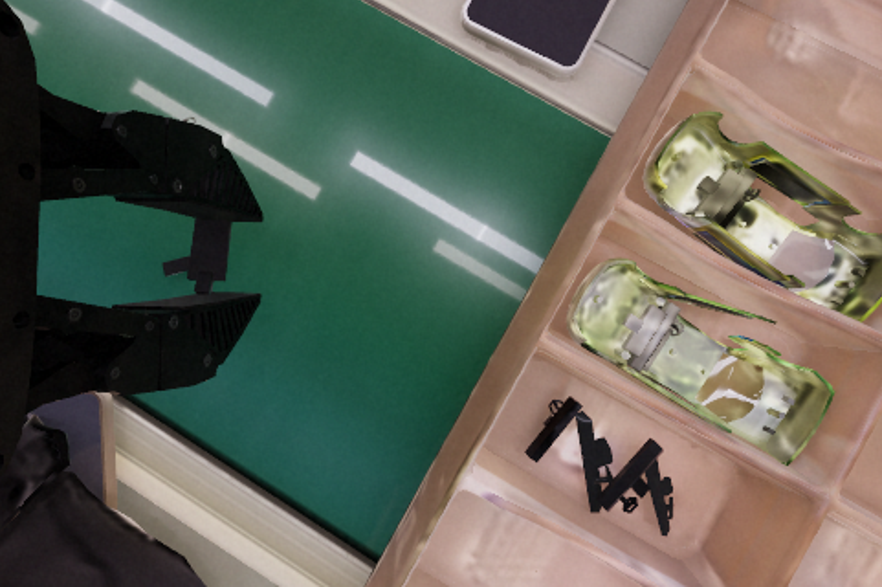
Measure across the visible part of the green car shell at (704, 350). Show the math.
True size ~ 13.8 cm
Edges: (583, 281), (822, 418)
Size in pixels = sqrt((822 - 583)**2 + (418 - 281)**2) = 275 px
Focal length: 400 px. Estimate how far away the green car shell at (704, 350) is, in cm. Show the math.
Distance = focal length * true size / size in pixels = 400 * 13.8 / 275 = 20.1 cm
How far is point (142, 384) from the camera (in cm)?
11.7
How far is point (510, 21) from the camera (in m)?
0.239
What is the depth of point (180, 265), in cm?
25.6
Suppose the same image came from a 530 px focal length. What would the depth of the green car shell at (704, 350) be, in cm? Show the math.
Distance = focal length * true size / size in pixels = 530 * 13.8 / 275 = 26.6 cm
